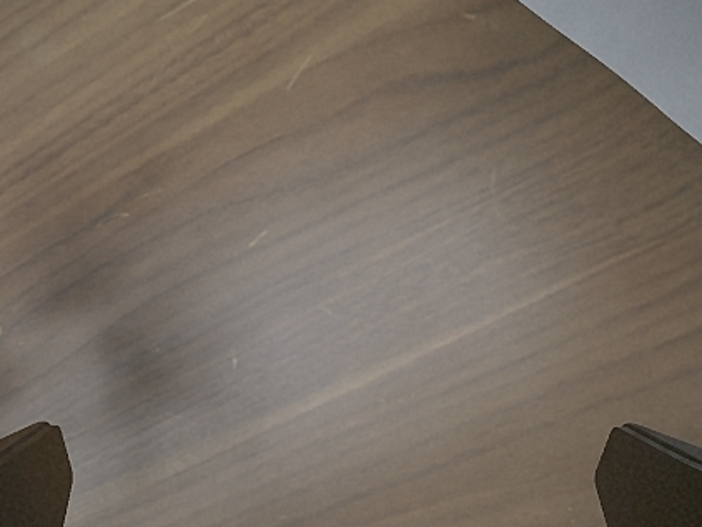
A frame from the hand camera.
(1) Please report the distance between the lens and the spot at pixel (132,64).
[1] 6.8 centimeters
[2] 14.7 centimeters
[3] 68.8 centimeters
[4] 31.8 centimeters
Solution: 4
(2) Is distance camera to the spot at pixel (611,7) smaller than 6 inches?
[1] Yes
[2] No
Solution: 2
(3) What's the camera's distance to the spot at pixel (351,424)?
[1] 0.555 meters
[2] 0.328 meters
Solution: 2
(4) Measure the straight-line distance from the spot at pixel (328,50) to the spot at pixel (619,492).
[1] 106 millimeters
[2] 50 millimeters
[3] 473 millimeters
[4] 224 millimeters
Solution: 4
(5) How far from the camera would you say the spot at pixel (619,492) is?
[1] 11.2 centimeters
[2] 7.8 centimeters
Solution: 1
